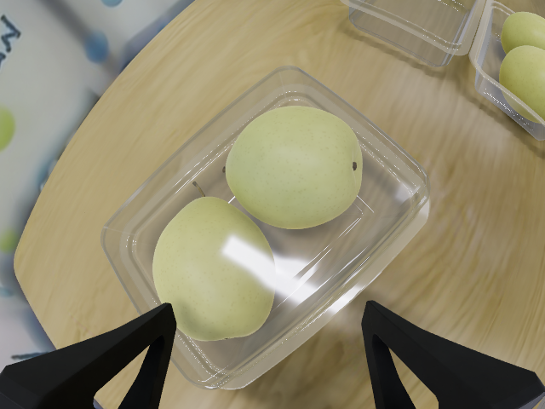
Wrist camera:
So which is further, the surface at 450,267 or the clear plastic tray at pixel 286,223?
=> surface at 450,267
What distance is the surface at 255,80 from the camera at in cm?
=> 23.6
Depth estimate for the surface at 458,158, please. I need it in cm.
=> 18.5
